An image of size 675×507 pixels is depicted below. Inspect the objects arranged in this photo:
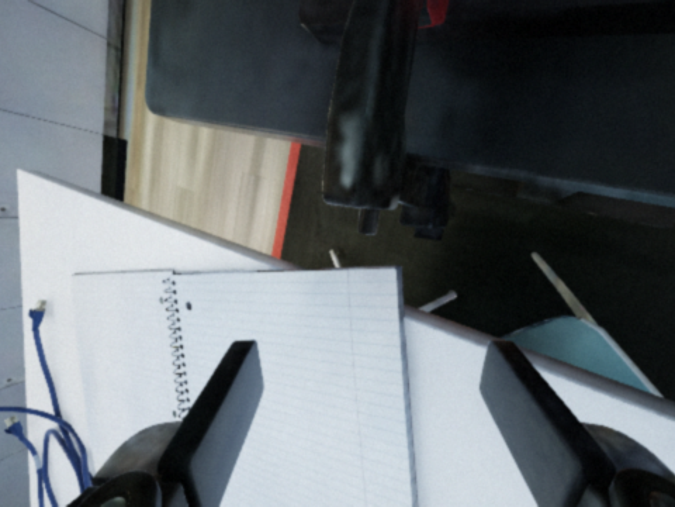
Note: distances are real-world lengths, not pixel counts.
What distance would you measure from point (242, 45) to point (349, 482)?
260 mm

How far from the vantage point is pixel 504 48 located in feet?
0.28

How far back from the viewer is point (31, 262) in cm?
42.5

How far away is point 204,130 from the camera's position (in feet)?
4.24

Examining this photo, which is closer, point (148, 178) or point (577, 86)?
point (577, 86)

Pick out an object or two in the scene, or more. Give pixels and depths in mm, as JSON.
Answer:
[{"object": "blue cable", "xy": [10, 421], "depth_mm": 484}]

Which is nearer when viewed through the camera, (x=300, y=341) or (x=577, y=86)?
(x=577, y=86)

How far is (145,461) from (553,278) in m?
0.66

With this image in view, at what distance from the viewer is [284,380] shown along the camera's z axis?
0.18m

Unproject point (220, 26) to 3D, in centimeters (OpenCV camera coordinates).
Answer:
(-6.4, -12.7, 15.4)

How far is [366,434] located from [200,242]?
0.19m

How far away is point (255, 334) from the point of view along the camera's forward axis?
0.20 m

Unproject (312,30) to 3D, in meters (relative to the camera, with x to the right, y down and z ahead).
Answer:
(-0.009, -0.093, 0.112)

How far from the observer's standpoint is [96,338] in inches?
13.15

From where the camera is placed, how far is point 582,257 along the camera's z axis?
63.2cm

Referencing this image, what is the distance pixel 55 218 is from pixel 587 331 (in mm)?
680

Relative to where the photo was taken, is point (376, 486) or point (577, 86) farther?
point (376, 486)

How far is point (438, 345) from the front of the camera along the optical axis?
137 millimetres
